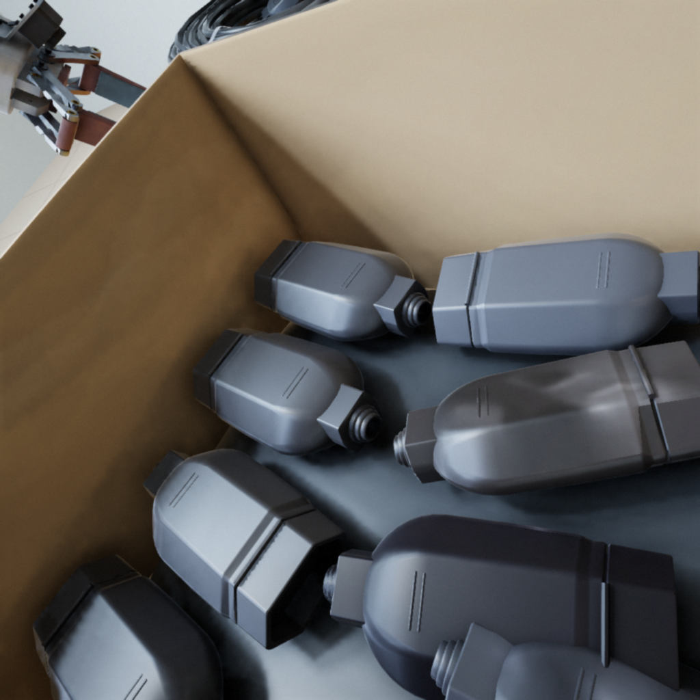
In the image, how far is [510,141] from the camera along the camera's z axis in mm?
227

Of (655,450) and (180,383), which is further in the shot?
(180,383)

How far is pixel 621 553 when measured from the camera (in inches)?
5.37

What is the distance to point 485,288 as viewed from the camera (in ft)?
0.65

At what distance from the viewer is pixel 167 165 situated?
252 mm

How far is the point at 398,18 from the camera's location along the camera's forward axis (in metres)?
0.21

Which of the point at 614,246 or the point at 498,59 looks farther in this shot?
the point at 498,59

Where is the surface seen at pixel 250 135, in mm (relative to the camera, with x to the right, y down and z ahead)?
(-48, -104, 278)

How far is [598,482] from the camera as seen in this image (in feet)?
0.55

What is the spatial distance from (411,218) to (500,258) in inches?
3.30

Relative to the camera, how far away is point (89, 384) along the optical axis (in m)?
0.23

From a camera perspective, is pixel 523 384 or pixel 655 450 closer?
pixel 655 450

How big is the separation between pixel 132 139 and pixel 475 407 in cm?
18.0

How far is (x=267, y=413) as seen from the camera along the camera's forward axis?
8.17 inches

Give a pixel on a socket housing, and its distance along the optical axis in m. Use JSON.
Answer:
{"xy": [290, 375], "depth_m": 0.211}

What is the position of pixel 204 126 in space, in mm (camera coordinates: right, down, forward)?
(-68, -104, 267)

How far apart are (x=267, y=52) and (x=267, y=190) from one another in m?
0.07

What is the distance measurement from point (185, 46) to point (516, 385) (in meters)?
0.60
